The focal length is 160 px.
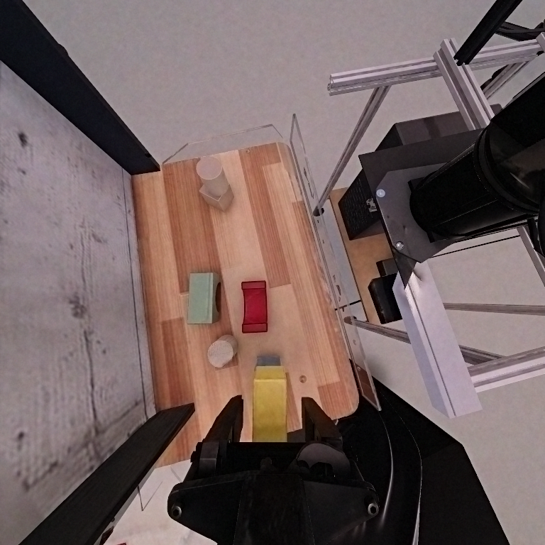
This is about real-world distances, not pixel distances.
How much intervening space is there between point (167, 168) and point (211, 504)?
34.5cm

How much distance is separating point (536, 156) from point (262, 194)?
252 mm

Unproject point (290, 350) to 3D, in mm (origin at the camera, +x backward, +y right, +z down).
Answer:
(-210, 23, 101)

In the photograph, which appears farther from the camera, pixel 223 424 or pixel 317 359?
pixel 317 359

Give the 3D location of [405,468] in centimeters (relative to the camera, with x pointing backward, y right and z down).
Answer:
(-22.0, 17.9, 26.3)

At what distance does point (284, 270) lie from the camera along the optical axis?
0.23m

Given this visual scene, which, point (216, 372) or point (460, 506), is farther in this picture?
point (460, 506)

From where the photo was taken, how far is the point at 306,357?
0.687 ft

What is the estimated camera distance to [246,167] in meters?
0.25

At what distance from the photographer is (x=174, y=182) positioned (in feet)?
0.80

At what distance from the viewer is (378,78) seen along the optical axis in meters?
0.30

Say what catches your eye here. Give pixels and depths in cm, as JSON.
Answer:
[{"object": "red block", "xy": [254, 318], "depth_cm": 19.9}, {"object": "cylinder", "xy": [226, 348], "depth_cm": 18.1}, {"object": "plain wooden block", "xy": [214, 201], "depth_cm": 21.5}, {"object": "green arch block", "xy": [204, 299], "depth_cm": 19.0}, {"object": "yellow block", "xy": [263, 381], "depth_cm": 13.7}]

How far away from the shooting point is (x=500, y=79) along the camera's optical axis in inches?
14.24

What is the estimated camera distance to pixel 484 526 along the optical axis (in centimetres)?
22.6

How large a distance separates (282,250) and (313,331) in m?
0.12

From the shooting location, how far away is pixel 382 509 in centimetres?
19.5

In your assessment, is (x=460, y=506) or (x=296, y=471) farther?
(x=460, y=506)

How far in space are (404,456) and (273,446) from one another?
10.46 inches
